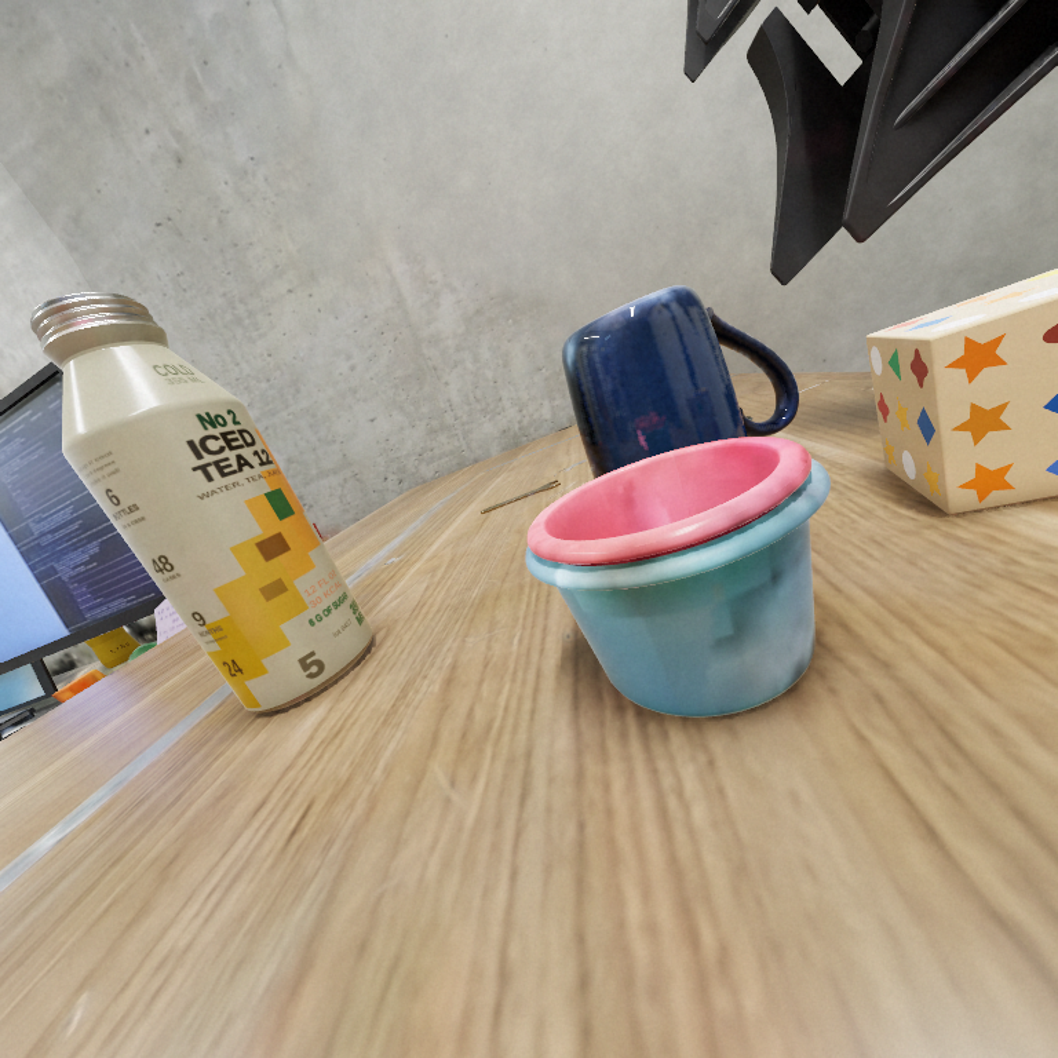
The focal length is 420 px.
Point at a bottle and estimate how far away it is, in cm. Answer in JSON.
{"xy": [236, 496], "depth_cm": 17.1}
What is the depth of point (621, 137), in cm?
76.5
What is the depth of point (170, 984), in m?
0.090
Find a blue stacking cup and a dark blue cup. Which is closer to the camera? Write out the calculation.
Blue stacking cup: at (649, 624), depth ≈ 8.9 cm
Dark blue cup: at (630, 357), depth ≈ 18.7 cm
Comparison: 8.9 < 18.7
Closer: blue stacking cup
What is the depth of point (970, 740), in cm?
7.4
